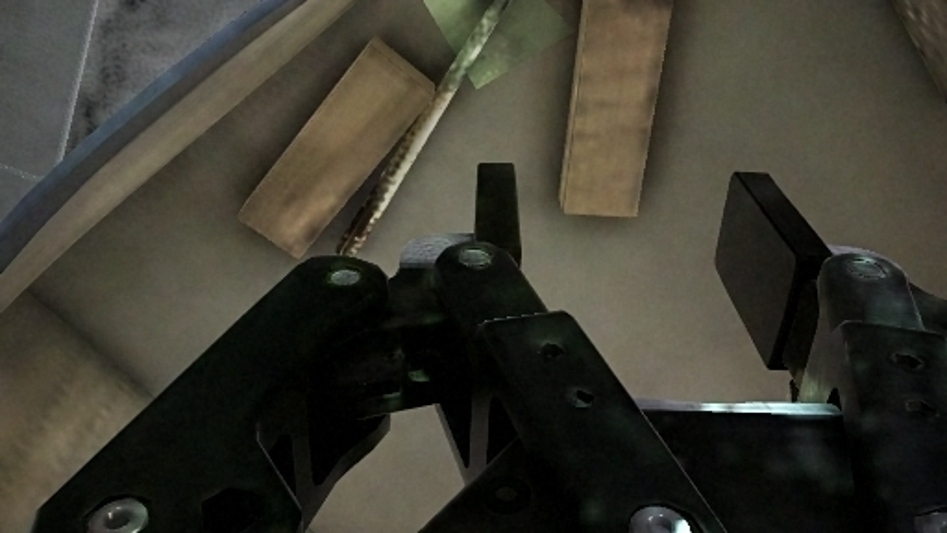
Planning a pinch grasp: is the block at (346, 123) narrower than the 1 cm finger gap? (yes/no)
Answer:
no
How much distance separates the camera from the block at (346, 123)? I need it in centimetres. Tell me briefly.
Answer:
26.9 cm, roughly.
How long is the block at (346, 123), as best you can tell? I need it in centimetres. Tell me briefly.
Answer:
My estimate is 7.7 cm.
